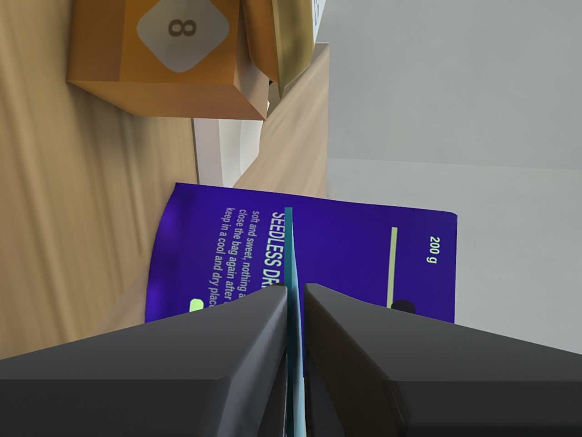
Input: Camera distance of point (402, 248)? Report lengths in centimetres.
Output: Depth: 35.5 centimetres.
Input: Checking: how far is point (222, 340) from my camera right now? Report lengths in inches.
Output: Somewhere near 1.8 inches.
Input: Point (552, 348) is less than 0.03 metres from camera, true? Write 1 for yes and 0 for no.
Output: 0
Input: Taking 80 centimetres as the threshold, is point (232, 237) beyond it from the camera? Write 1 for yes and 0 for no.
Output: 0
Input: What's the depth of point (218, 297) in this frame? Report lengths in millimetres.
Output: About 336 millimetres.
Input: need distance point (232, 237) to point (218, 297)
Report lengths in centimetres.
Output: 4.1 centimetres
